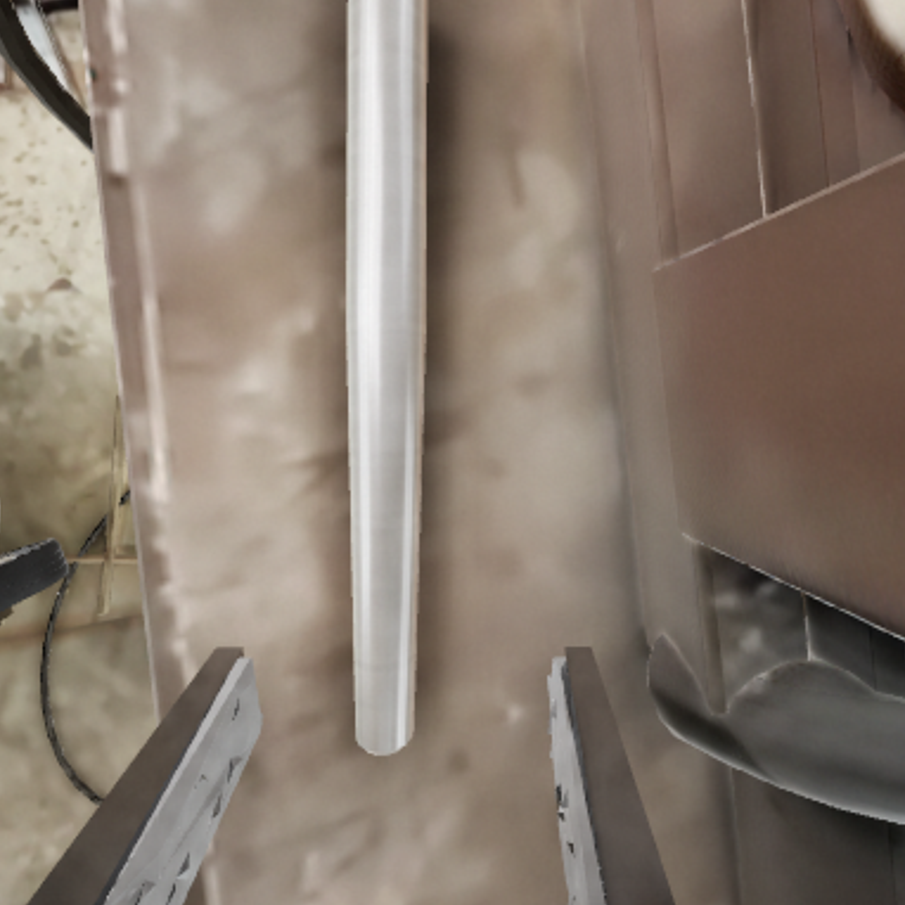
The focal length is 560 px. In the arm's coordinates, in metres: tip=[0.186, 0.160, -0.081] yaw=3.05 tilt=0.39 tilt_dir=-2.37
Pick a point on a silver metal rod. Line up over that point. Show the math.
Silver metal rod: at (389, 726)
Going straight down, the gripper lands at: (398, 657)
Gap right in the image ≈ -0.002 m
Gap up in the image ≈ -0.012 m
Image right, in the arm's axes = (cos(yaw), sin(yaw)) = (cos(3.05), sin(3.05)) = (-0.996, 0.091)
Image up, in the arm's axes = (-sin(yaw), cos(yaw)) = (-0.091, -0.996)
Move = gap right * image right + gap up * image up = -0.002 * (-0.996, 0.091) + (-0.012) * (-0.091, -0.996) = (0.003, 0.012) m
Target = tip + move = (0.186, 0.160) + (0.003, 0.012) = (0.189, 0.172) m
Distance to move = sqrt(0.003^2 + 0.012^2) = 0.012 m
Lined up before moving (within 0.02 m)? 0.012 < 0.02, so yes
